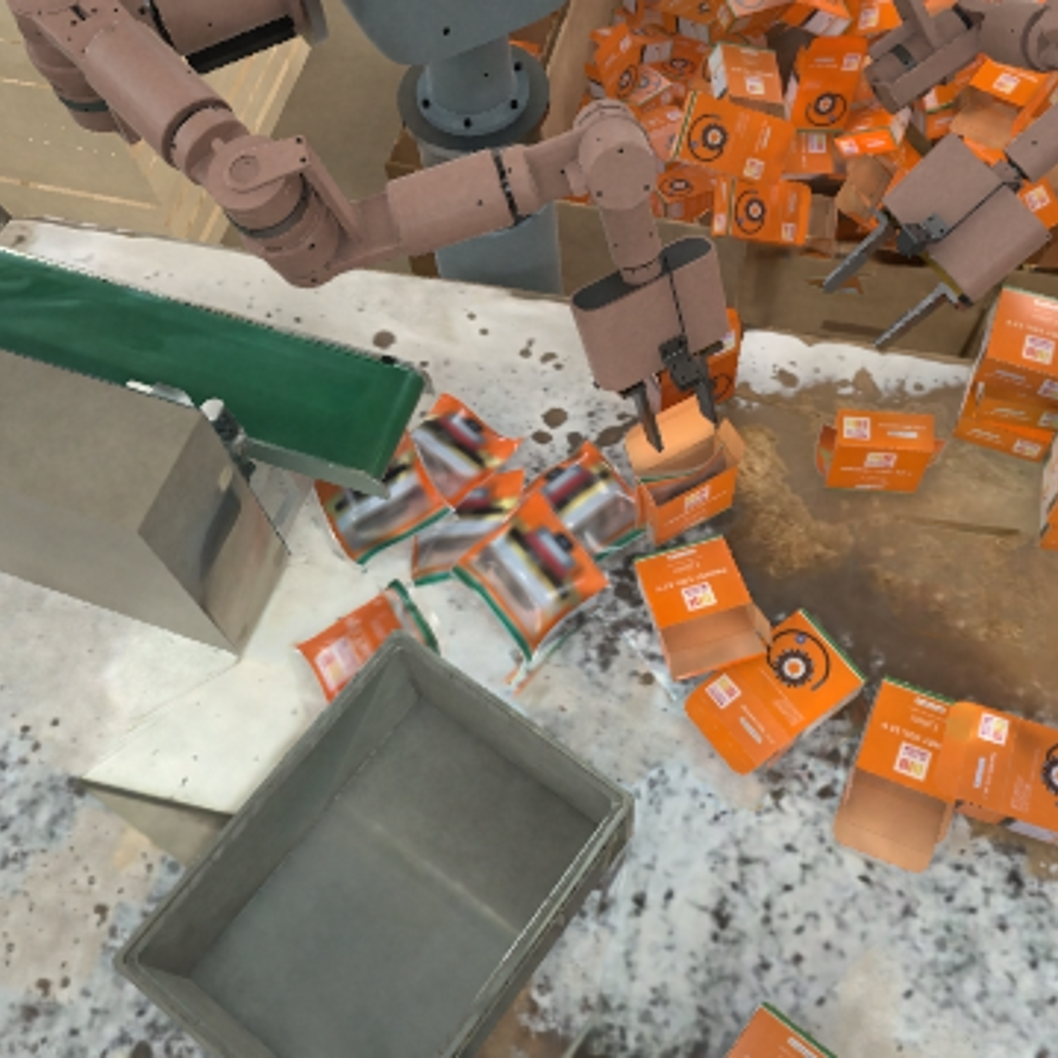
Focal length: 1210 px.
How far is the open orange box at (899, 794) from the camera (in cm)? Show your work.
Physical span ≈ 17.8 cm
Opposite edges: (879, 857), (933, 694)
Span in the image = √((933 − 879)² + (857 − 694)²) = 172 px
Distance from the camera = focal length × physical span ÷ span in the image = 1210 × 17.8 ÷ 172 = 125.2 cm
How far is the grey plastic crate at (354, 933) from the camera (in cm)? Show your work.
Physical span ≈ 33.0 cm
Opposite edges: (258, 786), (511, 1001)
Span in the image = √((511 − 258)² + (1001 − 786)²) = 332 px
Distance from the camera = focal length × physical span ÷ span in the image = 1210 × 33.0 ÷ 332 = 120.3 cm
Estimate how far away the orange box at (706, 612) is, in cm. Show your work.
Physical span ≈ 14.9 cm
Opposite edges: (683, 543), (724, 666)
Span in the image = √((724 − 683)² + (666 − 543)²) = 130 px
Distance from the camera = focal length × physical span ÷ span in the image = 1210 × 14.9 ÷ 130 = 138.7 cm
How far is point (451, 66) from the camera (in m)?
1.356
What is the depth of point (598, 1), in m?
2.564
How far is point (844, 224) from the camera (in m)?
2.221
